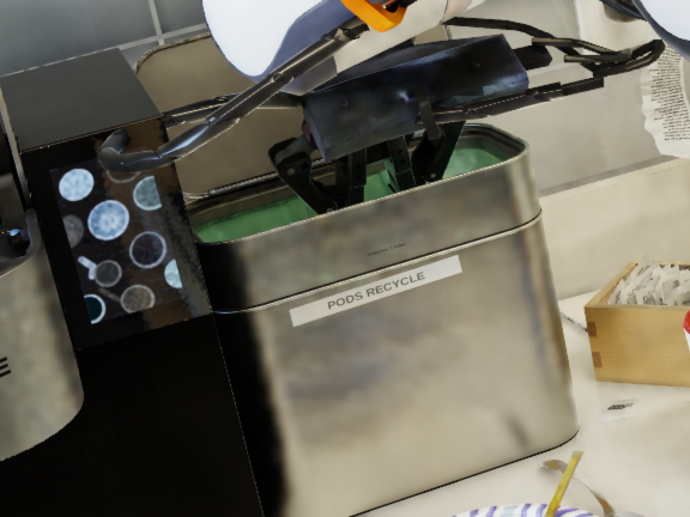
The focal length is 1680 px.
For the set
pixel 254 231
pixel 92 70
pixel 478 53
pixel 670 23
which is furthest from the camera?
pixel 254 231

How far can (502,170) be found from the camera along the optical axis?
3.639 feet

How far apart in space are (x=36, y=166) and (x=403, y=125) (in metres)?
0.22

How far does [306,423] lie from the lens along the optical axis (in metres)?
1.12

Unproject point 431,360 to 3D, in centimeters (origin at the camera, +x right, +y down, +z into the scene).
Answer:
(5.8, 6.9, 113.1)

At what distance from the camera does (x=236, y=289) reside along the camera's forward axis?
42.53 inches

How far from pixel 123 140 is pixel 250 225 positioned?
277 mm

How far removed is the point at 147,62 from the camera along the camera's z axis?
3.861 ft

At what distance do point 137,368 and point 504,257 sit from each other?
0.28 meters

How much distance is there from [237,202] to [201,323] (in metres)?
0.22

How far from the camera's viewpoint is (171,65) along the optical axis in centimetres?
118.0

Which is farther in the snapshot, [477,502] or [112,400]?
[477,502]

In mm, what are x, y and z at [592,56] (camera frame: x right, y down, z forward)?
(143, -117, 976)

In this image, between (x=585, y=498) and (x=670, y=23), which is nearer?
(x=670, y=23)

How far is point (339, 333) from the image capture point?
110.5cm

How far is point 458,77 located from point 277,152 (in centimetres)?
15.9

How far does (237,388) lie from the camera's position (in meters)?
1.11

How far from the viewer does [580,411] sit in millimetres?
1227

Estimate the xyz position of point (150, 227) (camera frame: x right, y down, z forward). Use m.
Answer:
(-0.110, -0.017, 0.948)

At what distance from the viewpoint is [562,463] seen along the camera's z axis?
1.13 metres

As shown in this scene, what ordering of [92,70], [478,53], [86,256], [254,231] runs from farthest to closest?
[254,231] > [92,70] > [478,53] > [86,256]

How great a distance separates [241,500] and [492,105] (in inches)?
10.99
